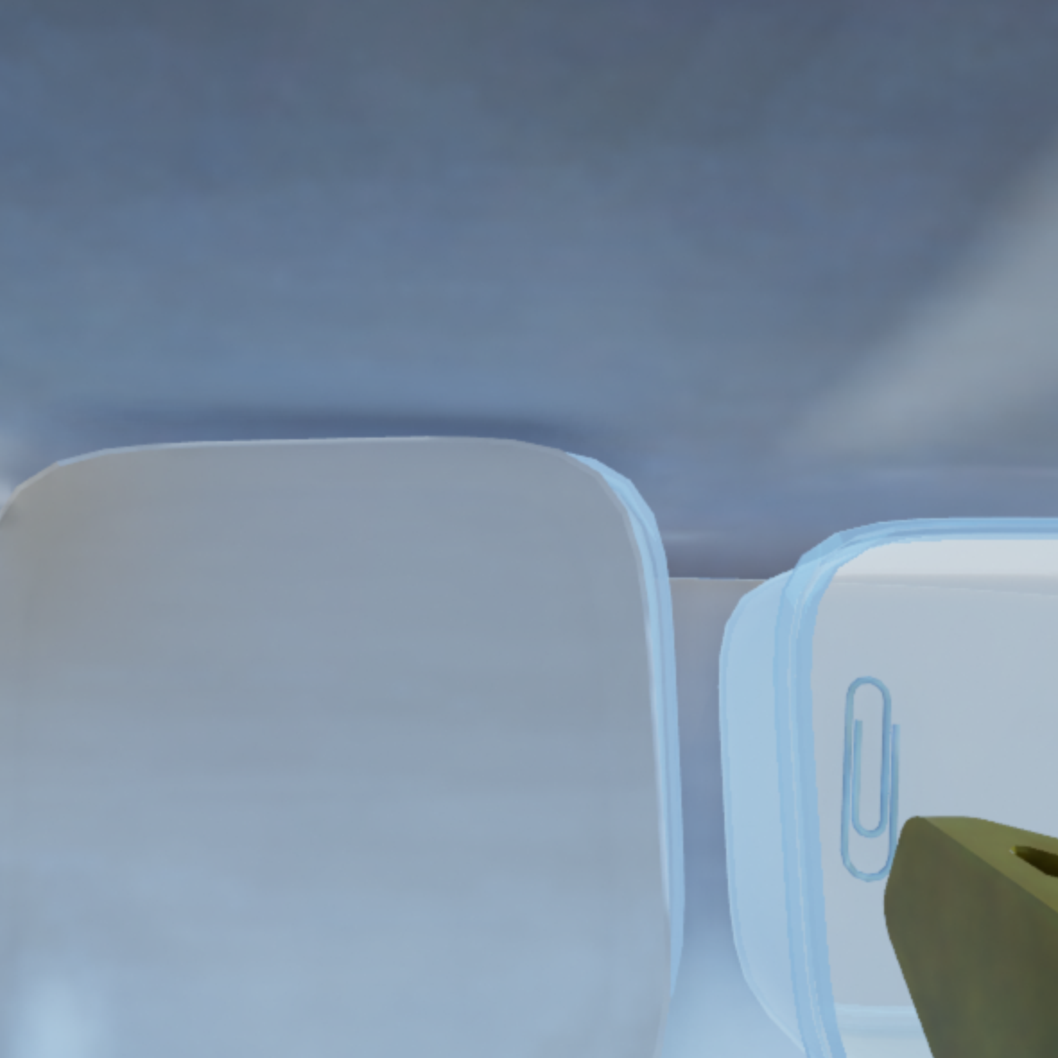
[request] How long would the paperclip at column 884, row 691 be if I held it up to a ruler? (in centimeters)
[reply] I'd put the paperclip at column 884, row 691 at 3.1 cm.
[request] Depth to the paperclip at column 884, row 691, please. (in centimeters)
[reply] The camera is 15.4 cm from the paperclip at column 884, row 691.
